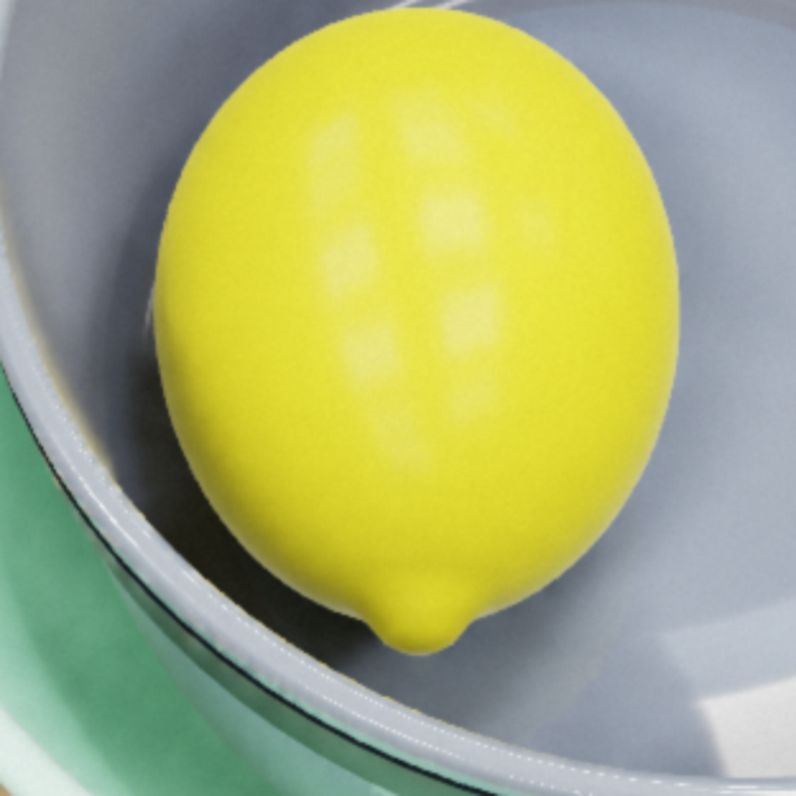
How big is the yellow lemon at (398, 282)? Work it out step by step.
True size: about 5.4 cm
Opposite edges: (265, 64), (571, 565)
Size in pixels = sqrt((571 - 265)^2 + (565 - 64)^2) = 587 px
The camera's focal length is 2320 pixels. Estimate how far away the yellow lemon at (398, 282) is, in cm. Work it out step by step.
Depth = focal length * true size / size in pixels = 2320 * 5.4 / 587 = 21.3 cm
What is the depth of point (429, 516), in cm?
20.0
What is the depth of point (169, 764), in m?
0.24
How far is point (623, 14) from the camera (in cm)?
26.6
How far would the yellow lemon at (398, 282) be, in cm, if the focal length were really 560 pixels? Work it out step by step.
Depth = focal length * true size / size in pixels = 560 * 5.4 / 587 = 5.2 cm
